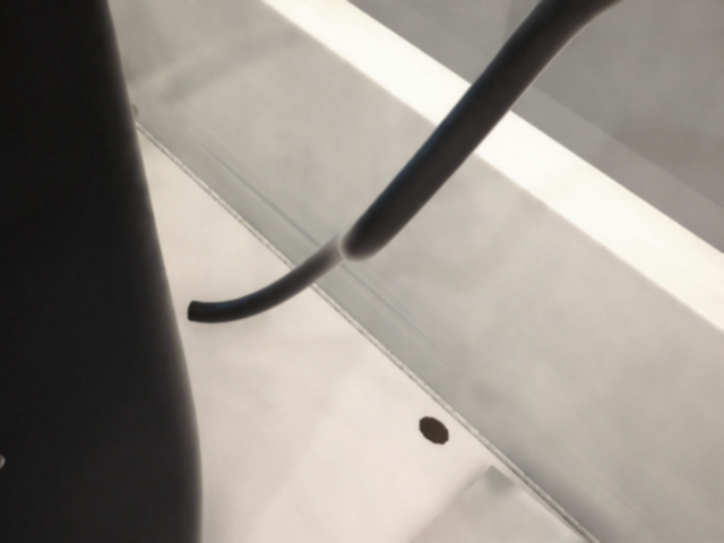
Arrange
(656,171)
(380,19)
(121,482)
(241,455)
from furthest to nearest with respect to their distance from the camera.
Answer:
(241,455) → (380,19) → (656,171) → (121,482)

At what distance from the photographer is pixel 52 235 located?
146mm

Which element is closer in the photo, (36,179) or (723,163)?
(36,179)

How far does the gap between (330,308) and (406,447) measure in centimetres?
6.2

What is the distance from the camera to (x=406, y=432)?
318 millimetres

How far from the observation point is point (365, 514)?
298 millimetres

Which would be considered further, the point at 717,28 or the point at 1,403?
the point at 717,28

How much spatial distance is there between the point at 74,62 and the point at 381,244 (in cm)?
6.1

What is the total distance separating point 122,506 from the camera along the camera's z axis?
21.0 cm

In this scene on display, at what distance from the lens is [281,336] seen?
34.3cm

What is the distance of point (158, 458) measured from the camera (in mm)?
208

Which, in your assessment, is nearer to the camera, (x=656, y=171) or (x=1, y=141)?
(x=1, y=141)

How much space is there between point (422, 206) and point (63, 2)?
0.06 m

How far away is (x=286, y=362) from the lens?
1.100 ft

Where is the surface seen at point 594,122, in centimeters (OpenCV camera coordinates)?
(5.6, -3.6, 24.3)

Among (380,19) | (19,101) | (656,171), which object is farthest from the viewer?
(380,19)

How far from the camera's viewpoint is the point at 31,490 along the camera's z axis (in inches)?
7.17

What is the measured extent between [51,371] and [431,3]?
0.15 m

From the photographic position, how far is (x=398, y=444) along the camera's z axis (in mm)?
315

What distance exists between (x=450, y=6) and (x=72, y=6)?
0.15m

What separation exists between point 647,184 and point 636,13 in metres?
0.04

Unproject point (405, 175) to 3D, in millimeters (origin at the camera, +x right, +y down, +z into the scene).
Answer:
(7, -15, 158)

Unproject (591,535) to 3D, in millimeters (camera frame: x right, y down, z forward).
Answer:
(67, 77, 296)
